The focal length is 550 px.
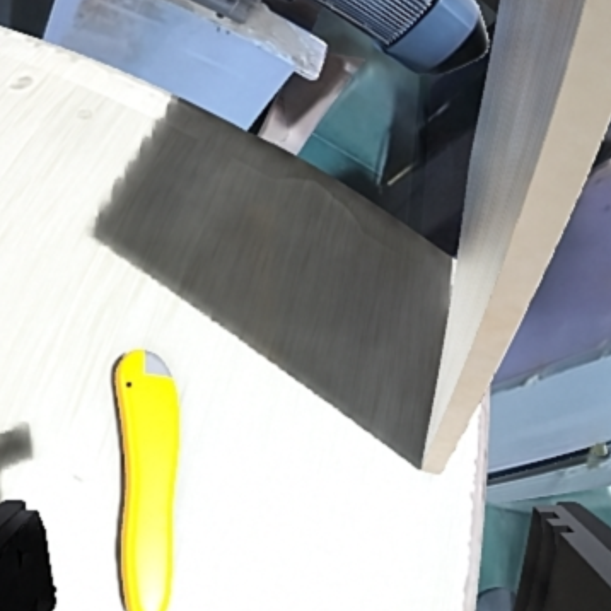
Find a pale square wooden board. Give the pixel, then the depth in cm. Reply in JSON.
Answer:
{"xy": [560, 7], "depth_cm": 13.8}

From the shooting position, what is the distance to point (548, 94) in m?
0.146

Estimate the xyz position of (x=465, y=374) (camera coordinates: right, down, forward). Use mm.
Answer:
(78, 32, 261)

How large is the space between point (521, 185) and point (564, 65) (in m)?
0.055

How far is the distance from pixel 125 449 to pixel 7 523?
23.1 centimetres

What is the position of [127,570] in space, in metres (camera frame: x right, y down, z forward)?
(-0.090, 0.128, 0.239)

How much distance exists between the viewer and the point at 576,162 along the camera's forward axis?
0.481ft

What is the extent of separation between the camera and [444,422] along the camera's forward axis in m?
0.310

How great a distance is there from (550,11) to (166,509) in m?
0.276

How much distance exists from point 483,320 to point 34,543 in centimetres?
19.9

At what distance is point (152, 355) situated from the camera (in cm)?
29.6

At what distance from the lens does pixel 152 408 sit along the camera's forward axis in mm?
282

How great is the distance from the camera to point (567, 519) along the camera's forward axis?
0.056 meters

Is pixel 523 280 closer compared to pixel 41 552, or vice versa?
pixel 41 552

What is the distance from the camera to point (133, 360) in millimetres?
288

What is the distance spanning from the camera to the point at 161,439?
277mm
